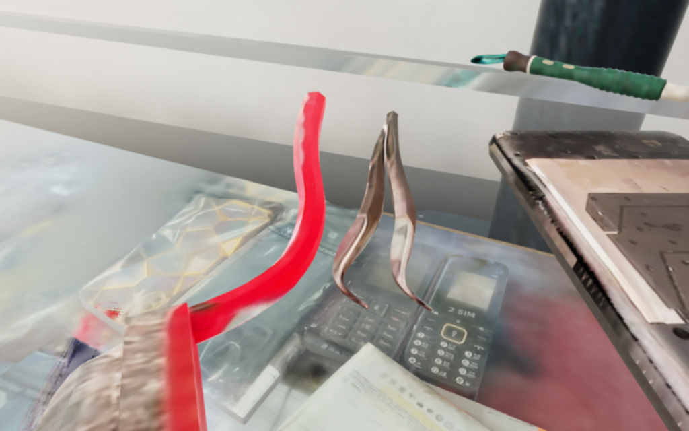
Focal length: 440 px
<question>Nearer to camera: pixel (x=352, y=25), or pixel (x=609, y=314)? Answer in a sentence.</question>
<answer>In this photo, of pixel (x=352, y=25) and pixel (x=609, y=314), the one closer to the camera is pixel (x=609, y=314).</answer>
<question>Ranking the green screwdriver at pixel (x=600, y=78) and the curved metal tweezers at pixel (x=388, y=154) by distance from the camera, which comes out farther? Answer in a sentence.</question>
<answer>Between the green screwdriver at pixel (x=600, y=78) and the curved metal tweezers at pixel (x=388, y=154), the more distant from the lens is the green screwdriver.</answer>
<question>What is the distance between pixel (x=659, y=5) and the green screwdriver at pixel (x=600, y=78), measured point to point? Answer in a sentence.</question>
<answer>Between pixel (x=659, y=5) and the green screwdriver at pixel (x=600, y=78), the distance is 0.334 m.</answer>
